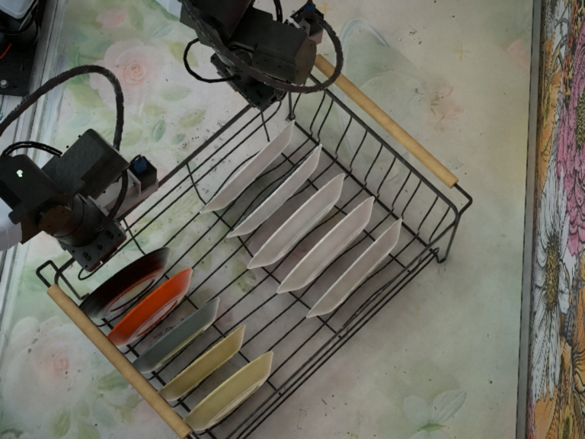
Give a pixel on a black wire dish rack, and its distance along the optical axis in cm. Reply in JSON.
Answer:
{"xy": [103, 343], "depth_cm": 136.0}

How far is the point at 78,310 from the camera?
137.8 centimetres

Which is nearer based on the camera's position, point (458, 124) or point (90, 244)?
point (90, 244)

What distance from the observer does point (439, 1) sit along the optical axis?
5.665 ft

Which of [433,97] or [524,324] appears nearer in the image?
[524,324]

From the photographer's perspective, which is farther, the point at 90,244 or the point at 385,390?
the point at 385,390

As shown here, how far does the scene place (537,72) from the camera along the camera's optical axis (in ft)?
5.556

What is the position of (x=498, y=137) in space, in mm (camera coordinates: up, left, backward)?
(119, -298, -1645)

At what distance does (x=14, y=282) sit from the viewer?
1.590 m

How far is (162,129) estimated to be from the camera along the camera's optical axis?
1666 mm

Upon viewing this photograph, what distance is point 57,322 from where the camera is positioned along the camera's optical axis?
1568 millimetres

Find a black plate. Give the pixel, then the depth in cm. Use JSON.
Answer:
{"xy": [125, 281], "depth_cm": 143.4}

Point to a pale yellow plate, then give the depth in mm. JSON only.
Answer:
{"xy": [194, 371], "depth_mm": 1389}

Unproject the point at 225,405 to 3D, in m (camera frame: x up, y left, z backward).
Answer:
(-0.226, 0.081, -1.386)

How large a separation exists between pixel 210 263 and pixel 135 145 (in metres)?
0.214

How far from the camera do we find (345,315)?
155.9cm

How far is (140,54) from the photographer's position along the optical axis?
171.0 centimetres

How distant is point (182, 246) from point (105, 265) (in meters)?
0.111

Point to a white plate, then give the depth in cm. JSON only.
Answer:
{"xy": [222, 200], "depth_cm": 149.2}

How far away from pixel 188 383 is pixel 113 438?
0.180 m

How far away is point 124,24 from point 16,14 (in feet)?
0.670
